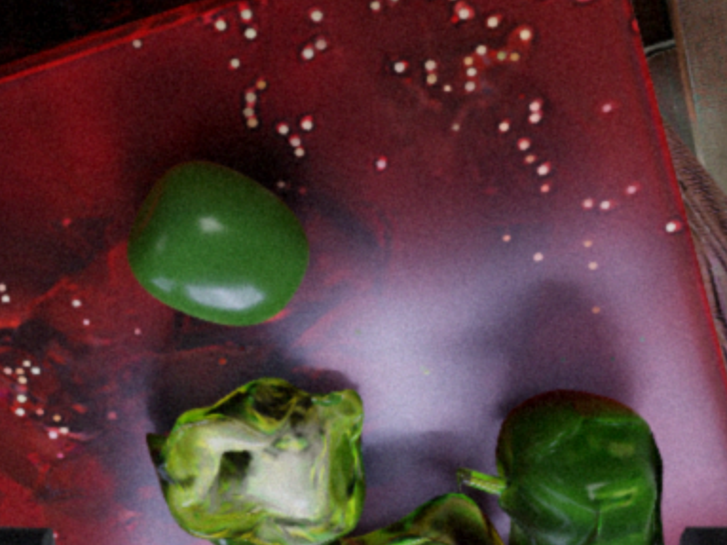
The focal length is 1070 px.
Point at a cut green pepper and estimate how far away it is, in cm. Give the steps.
Location: (242, 492)
Endpoints: (174, 521), (362, 433)
Size in the image = √((362 − 174)² + (521 − 433)²) = 208 px
Physical size ≈ 9.5 cm
Distance from the camera = focal length × physical size ÷ size in the image = 1070 × 9.5 ÷ 208 = 48.9 cm
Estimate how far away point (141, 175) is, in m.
0.449
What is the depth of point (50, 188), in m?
0.451
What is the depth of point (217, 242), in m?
0.403
